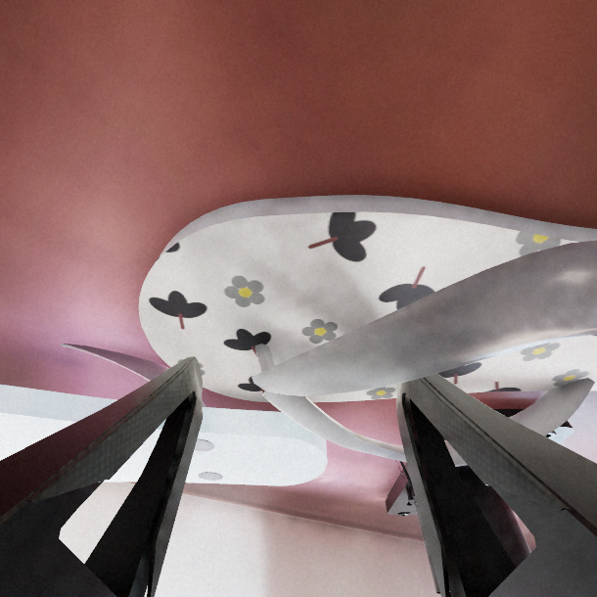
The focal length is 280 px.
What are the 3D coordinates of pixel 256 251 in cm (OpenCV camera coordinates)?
(-1.2, -1.4, 8.1)

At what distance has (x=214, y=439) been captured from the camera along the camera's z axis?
12.4 centimetres

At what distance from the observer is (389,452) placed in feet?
0.321

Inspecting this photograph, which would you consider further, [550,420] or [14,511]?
[550,420]

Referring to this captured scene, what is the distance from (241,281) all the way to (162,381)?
0.037 meters

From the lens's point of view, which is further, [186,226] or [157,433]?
[157,433]

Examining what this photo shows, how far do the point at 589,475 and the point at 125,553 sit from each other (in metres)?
0.099

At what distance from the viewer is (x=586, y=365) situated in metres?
0.117

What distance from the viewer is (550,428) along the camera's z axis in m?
0.116

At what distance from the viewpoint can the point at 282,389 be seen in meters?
0.089

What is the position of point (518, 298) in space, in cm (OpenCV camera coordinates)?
(4.3, 0.0, 5.6)

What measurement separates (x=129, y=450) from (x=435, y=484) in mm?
78

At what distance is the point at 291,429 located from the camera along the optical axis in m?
0.125

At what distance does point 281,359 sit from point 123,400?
0.059m

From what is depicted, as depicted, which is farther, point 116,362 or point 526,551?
point 526,551

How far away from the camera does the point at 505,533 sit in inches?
6.74

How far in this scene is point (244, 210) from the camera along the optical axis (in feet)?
0.258
